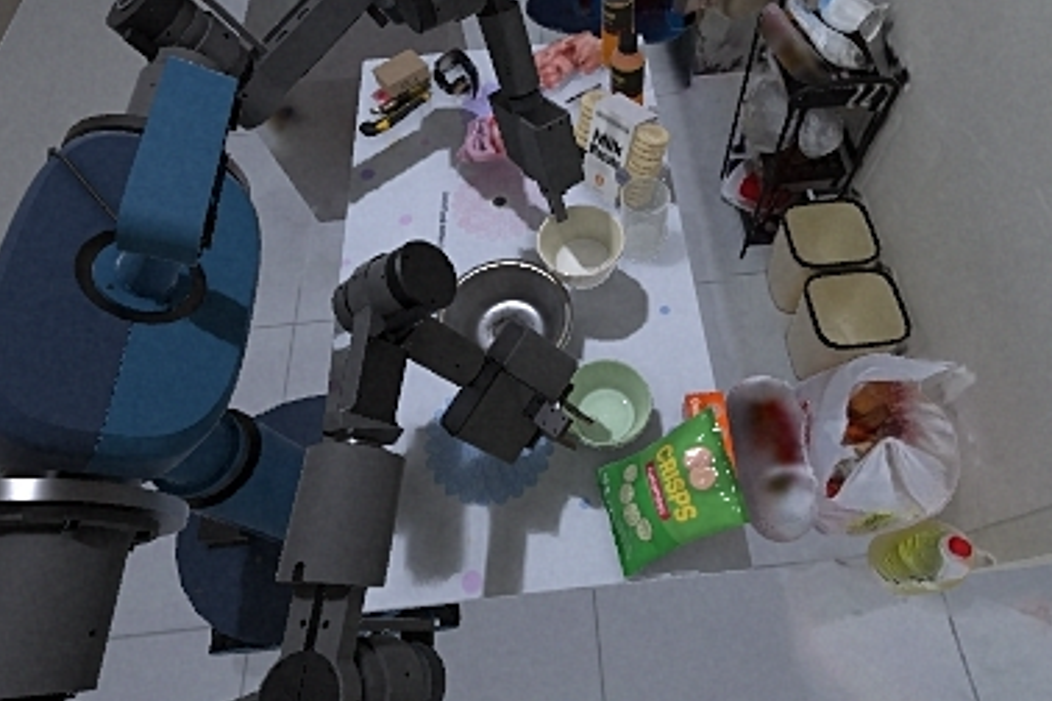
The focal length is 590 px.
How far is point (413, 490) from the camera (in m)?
0.774
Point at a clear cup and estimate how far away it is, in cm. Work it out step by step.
Position in the image: (641, 235)
Edge pixels: (645, 178), (645, 260)
Size in pixels = 260 - 178 = 82 px
True size ≈ 12.1 cm
Depth = focal length * true size / size in pixels = 590 * 12.1 / 82 = 87.1 cm
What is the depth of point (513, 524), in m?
0.752
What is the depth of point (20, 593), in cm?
41.7
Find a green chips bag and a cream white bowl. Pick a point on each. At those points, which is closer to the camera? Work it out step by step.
Green chips bag: at (635, 499), depth ≈ 69.8 cm
Cream white bowl: at (591, 235), depth ≈ 82.6 cm
Depths: 69.8 < 82.6
Answer: green chips bag
